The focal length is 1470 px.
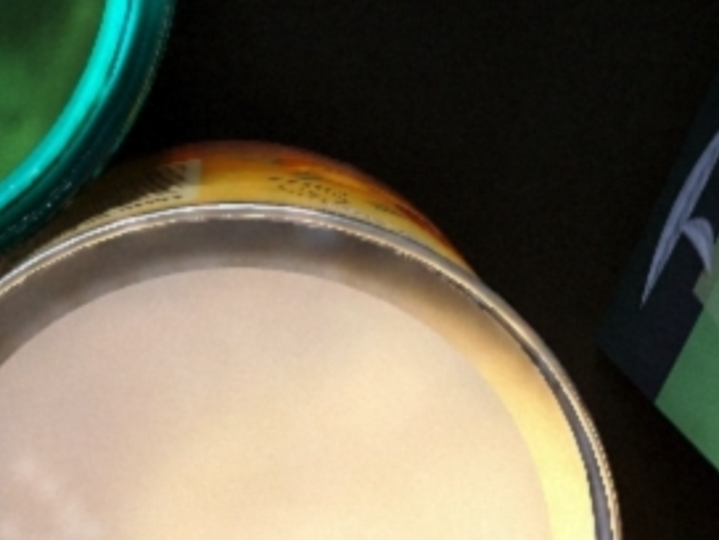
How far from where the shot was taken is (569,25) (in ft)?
0.766

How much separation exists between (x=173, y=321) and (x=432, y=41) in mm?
90

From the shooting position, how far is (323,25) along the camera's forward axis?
230 millimetres

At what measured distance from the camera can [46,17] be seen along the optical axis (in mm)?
164

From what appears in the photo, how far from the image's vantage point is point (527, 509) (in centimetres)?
16.6

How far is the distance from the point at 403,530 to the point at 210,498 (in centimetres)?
2.2

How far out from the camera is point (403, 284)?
0.160m

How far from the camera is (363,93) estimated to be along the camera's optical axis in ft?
0.764

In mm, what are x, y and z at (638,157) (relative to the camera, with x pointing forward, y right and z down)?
(238, 44, -18)

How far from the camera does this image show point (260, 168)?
0.188m

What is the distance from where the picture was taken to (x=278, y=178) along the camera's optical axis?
7.10 inches

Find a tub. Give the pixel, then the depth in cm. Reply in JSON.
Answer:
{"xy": [273, 207], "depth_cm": 15.3}

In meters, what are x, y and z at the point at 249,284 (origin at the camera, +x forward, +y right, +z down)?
(0.158, -0.012, 0.002)
